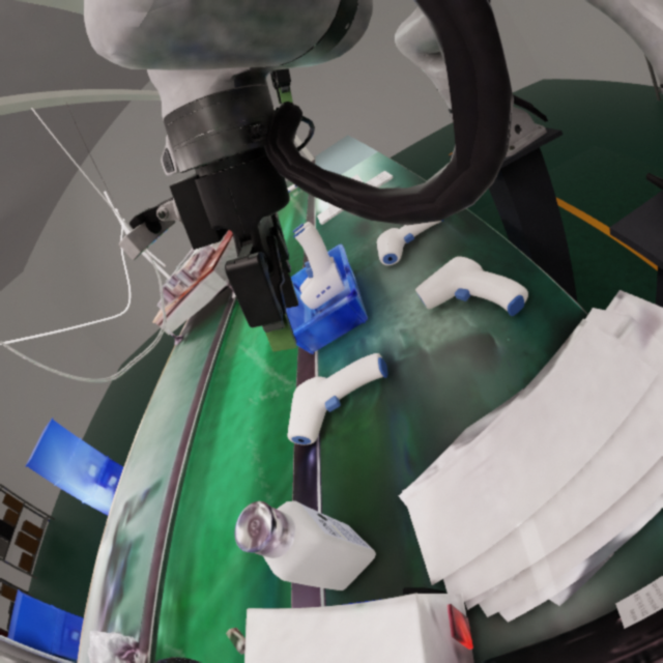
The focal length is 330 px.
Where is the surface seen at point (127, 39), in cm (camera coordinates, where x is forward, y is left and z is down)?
(7.3, 7.7, -11.0)

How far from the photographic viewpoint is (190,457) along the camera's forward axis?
0.619m

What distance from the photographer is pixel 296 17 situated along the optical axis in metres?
0.105

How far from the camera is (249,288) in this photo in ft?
0.763

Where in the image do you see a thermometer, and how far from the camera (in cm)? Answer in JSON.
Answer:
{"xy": [312, 409], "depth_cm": 40.5}

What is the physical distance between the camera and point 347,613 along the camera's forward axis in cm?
14.0

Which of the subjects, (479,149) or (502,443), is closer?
(479,149)

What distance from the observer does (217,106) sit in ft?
0.584

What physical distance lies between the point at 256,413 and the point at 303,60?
1.794 ft

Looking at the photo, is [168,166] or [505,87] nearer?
[505,87]

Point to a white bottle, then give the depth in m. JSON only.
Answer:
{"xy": [319, 563], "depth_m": 0.212}

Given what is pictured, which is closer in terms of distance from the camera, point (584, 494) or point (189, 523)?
point (584, 494)

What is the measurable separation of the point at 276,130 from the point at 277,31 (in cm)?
10.3

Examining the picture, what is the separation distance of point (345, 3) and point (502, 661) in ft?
1.329

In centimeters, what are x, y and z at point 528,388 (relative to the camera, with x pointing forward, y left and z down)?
(26.2, -18.1, 5.3)

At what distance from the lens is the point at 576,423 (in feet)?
0.695

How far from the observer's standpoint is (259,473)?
468mm

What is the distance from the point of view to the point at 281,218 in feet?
5.422

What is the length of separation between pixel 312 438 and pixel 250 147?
1.053ft
